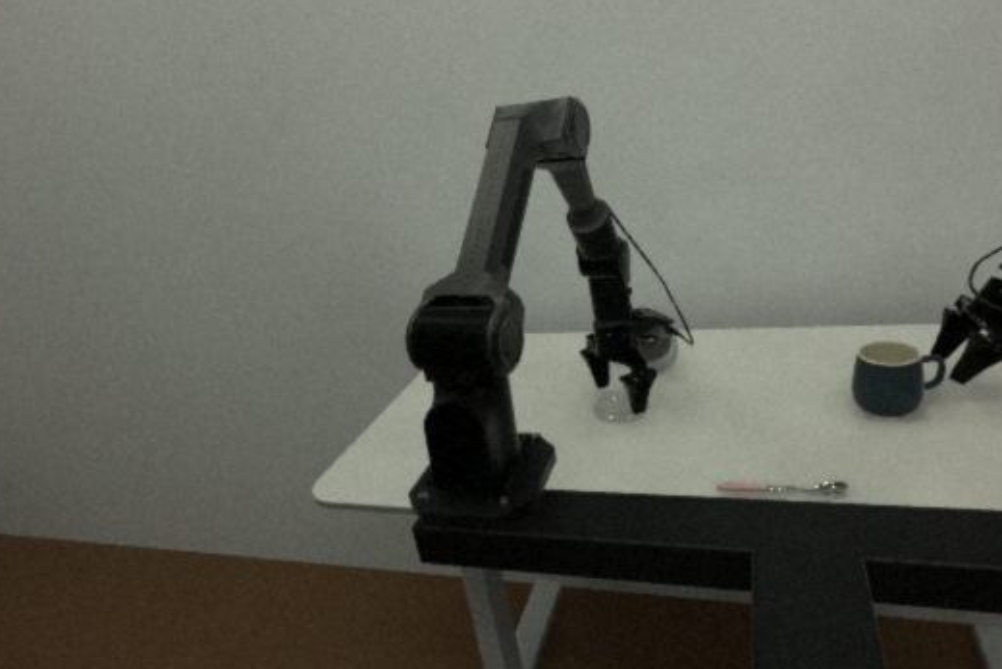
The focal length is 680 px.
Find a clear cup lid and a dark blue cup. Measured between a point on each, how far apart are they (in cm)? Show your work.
Clear cup lid: pixel (617, 400), depth ≈ 113.0 cm
Dark blue cup: pixel (891, 394), depth ≈ 93.8 cm
Difference in the image plane ≈ 35.2 cm
Depth difference = 113.0 - 93.8 = 19.2 cm
Distance = √(difference in the image plane² + depth difference²) = √(35.2² + 19.2²) = 40.1 cm
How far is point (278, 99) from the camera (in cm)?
146.6
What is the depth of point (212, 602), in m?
1.96
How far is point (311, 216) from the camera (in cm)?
156.2
